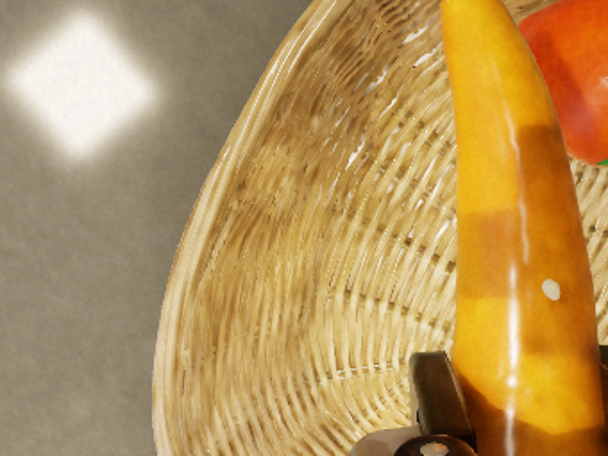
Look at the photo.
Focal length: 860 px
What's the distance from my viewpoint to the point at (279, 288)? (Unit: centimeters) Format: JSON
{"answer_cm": 23.9}
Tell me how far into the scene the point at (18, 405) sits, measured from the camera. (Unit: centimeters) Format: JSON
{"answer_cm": 27.6}
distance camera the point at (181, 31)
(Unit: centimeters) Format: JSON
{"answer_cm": 24.6}
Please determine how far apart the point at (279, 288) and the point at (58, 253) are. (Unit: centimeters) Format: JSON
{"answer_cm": 7.2}
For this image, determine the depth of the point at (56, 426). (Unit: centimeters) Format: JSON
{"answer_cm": 27.7}
